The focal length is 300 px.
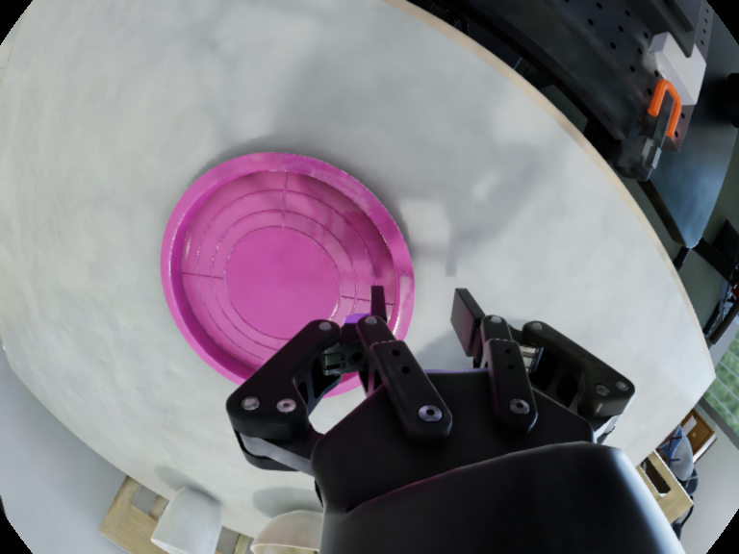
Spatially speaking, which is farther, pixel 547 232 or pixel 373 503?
pixel 547 232

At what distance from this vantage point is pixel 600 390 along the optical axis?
7.4 centimetres

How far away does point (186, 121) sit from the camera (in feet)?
0.512

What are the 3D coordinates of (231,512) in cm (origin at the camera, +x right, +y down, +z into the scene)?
(-22.7, 38.6, 35.0)

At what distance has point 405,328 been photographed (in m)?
0.188

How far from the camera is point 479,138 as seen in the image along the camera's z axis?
161mm

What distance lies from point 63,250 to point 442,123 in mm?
356

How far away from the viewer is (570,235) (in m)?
0.182

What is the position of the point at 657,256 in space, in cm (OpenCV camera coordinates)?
(26.4, -1.9, 18.4)

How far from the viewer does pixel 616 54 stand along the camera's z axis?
0.125 m

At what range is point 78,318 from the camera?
0.713 ft

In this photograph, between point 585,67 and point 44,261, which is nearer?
point 585,67

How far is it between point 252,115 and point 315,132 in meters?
0.042

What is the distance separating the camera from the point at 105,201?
17.4 cm

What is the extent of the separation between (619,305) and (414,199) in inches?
8.27

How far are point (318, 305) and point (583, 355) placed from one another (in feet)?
0.525

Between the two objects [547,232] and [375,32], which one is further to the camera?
[547,232]
